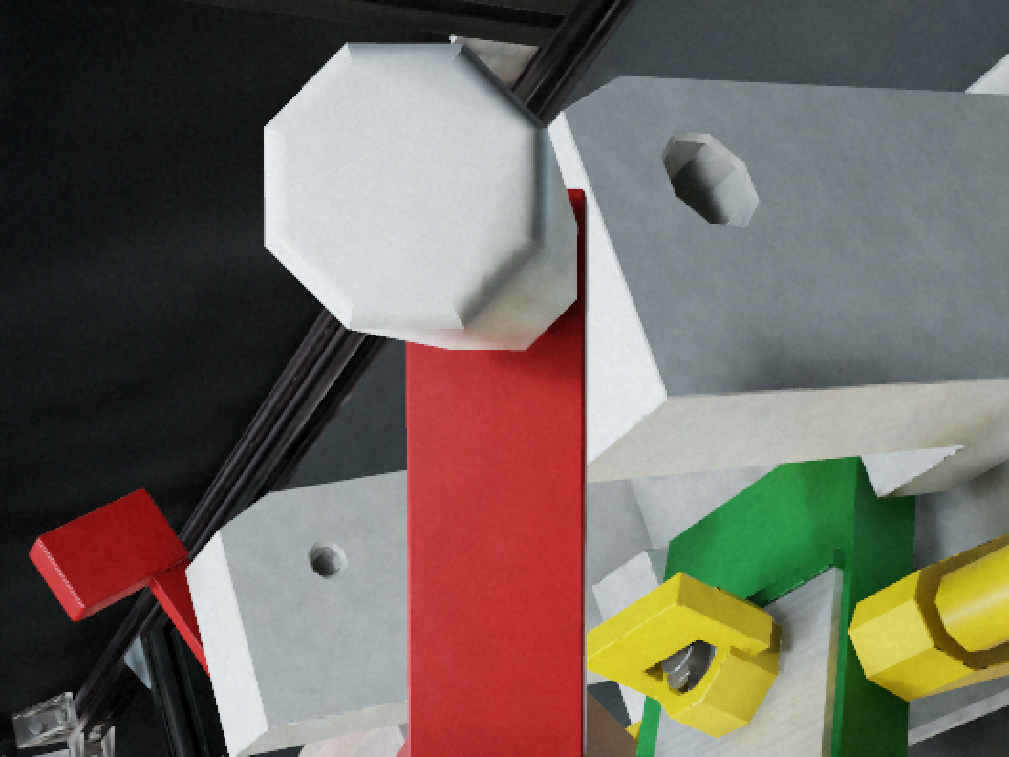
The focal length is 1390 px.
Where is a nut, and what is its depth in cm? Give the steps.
Location: (612, 647)
Endpoints: (624, 609), (767, 692)
Span in the image = √((767 - 624)² + (692 - 609)²) = 165 px
Physical span ≈ 3.2 cm
Depth = focal length × physical span / span in the image = 1390 × 3.2 / 165 = 27.0 cm
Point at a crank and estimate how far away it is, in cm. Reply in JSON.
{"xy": [411, 211], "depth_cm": 7.2}
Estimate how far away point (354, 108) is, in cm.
7.2
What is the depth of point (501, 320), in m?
0.085
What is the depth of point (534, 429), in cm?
12.5
